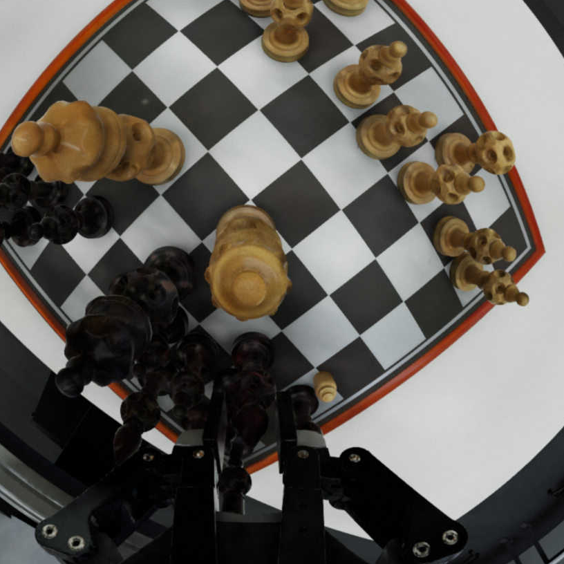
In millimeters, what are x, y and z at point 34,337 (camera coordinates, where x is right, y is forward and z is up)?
(-222, 213, -50)

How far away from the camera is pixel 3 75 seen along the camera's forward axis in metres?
0.14

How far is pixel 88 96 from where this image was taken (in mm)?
148

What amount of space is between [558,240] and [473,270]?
0.16m

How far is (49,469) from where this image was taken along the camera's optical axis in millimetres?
216

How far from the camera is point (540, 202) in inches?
8.21

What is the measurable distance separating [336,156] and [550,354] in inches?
13.29

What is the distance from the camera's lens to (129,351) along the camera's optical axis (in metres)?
0.09

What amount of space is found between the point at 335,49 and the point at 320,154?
0.07 metres

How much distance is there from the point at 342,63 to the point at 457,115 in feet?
0.28

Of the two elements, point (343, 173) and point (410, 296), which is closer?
point (343, 173)

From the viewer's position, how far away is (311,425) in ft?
0.59

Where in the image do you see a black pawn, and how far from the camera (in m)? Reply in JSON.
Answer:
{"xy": [14, 198], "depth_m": 0.119}

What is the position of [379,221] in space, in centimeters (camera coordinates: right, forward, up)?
(6.2, 18.7, 3.8)

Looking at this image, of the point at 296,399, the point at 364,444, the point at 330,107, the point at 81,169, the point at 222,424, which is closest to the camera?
the point at 81,169

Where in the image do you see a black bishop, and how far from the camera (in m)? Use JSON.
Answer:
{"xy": [253, 423], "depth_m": 0.130}

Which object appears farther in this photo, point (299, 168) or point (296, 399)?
point (296, 399)

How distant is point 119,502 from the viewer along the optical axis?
75mm

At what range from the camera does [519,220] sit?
193mm
